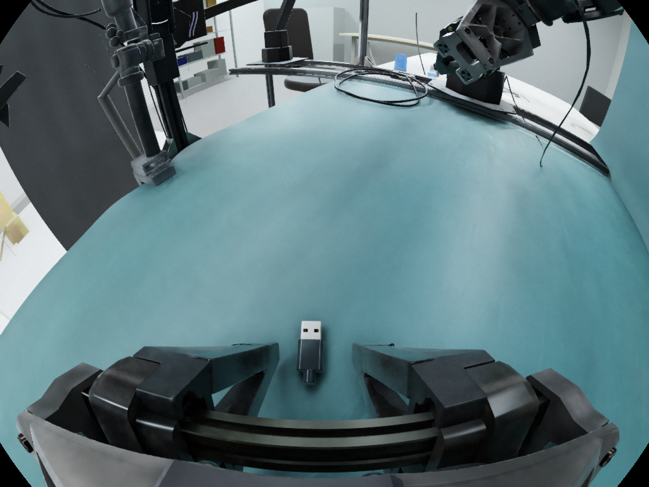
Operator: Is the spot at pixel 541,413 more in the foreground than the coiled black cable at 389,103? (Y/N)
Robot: Y
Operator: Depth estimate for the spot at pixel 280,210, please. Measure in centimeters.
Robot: 22.3 cm
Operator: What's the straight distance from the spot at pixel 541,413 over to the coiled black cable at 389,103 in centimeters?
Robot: 47.4 cm
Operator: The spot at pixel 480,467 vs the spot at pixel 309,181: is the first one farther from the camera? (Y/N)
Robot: N
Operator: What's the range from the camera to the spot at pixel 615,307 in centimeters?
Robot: 13.9 cm
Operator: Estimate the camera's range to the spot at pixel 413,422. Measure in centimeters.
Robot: 4.9 cm
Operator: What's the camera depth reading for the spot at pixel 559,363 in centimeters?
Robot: 12.0 cm
